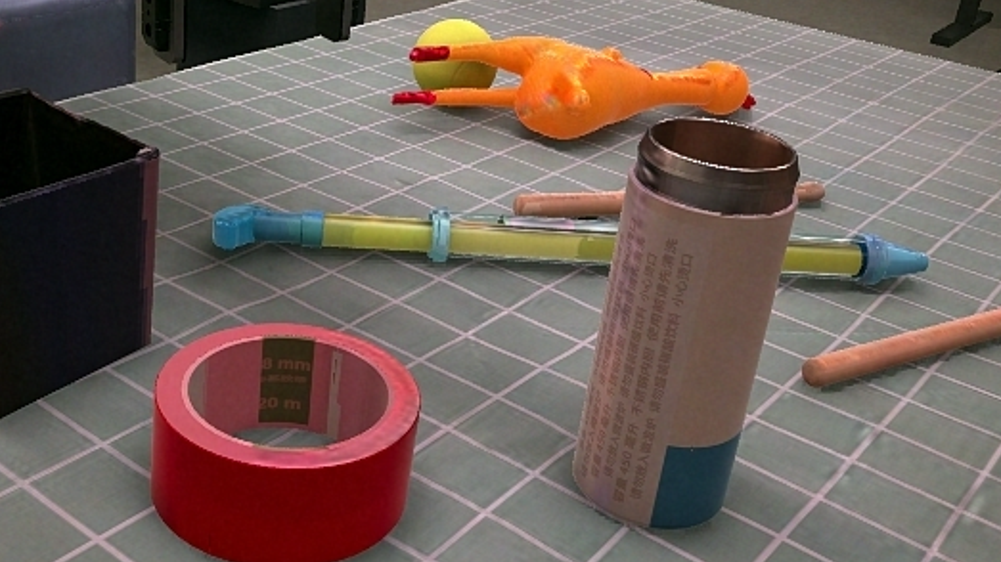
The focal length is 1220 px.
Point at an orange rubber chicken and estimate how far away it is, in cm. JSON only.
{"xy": [544, 100], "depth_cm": 88.2}
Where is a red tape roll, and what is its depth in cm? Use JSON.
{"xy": [312, 503], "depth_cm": 44.0}
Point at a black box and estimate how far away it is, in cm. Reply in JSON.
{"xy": [39, 281], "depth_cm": 51.7}
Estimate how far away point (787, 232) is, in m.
0.451
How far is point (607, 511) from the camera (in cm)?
49.7
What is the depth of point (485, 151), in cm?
87.4
